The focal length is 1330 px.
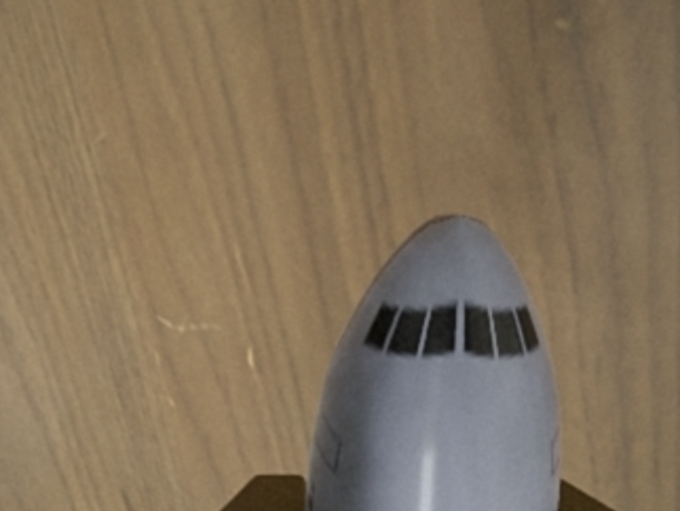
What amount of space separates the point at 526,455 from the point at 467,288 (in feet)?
0.037

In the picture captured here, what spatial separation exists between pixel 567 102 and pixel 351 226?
0.065 metres

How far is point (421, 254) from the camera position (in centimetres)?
7.7

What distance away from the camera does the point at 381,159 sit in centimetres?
31.0

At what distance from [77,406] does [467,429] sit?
0.336 metres

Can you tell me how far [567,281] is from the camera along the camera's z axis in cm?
31.0

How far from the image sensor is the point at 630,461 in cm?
33.2

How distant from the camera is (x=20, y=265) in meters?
0.374

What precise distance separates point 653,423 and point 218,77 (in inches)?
5.23

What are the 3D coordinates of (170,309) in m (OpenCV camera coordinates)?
(-0.046, 0.015, 0.362)

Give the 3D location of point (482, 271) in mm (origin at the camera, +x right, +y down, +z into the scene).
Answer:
(8, 1, 77)

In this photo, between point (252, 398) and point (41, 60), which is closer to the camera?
point (41, 60)

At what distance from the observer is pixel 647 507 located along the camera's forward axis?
0.338m

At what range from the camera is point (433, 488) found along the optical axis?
0.078m

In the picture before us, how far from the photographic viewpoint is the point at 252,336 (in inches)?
14.02

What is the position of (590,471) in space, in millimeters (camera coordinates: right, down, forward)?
(63, 55, 339)

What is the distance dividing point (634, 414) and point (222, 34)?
0.133 meters

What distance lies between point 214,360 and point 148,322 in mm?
21

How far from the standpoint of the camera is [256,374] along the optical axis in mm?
364
